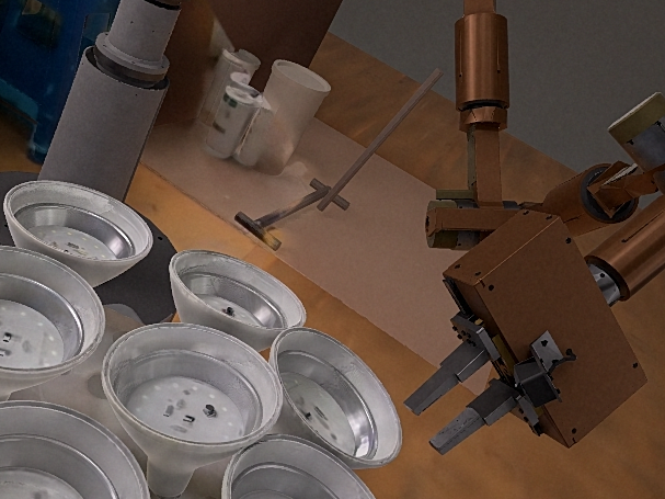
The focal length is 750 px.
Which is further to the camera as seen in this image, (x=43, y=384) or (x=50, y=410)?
(x=43, y=384)

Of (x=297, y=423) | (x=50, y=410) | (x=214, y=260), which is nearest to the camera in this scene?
(x=50, y=410)

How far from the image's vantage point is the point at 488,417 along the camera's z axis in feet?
1.851

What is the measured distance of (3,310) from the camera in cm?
49.8

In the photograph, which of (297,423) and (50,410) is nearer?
(50,410)

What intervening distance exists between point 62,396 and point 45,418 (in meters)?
0.137

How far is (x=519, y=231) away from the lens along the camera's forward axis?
0.559 meters

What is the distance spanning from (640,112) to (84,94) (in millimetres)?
952

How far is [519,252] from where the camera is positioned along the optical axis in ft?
1.770

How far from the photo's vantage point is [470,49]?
945mm

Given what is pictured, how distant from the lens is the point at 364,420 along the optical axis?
0.595 metres

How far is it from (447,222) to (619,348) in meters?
0.337

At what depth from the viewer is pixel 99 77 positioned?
1.237 m

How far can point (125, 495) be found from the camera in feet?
1.323

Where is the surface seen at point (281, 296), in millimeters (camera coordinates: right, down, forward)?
(-45, 40, 650)

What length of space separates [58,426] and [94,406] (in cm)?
13.8

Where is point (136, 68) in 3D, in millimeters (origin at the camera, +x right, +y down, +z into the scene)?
(-336, -310, 1242)

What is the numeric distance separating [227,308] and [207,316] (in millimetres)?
76

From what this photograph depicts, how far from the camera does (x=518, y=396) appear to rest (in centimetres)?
56.5

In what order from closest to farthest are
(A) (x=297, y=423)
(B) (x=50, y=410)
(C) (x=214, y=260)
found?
(B) (x=50, y=410) → (A) (x=297, y=423) → (C) (x=214, y=260)

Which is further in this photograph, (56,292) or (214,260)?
(214,260)

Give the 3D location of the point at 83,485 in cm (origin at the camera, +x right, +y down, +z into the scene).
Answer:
(-13.8, 13.1, 41.4)

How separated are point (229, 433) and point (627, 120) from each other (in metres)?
0.388
